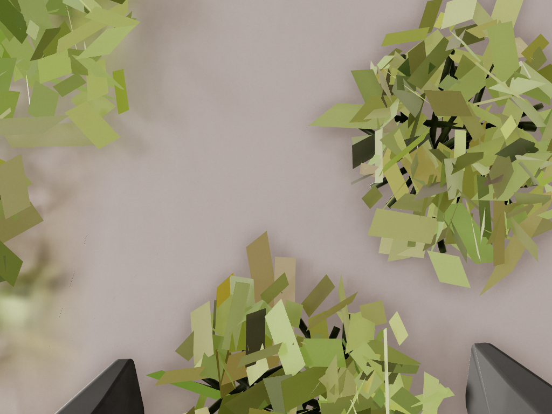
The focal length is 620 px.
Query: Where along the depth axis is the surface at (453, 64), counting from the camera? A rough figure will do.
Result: 5 inches
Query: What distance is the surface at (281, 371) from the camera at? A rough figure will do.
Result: 4 inches
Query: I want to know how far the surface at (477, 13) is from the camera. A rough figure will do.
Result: 5 inches
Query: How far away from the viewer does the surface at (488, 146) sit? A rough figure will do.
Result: 4 inches
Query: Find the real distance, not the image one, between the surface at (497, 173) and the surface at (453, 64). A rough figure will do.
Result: 1 inch
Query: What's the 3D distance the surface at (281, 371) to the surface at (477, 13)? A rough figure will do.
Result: 3 inches
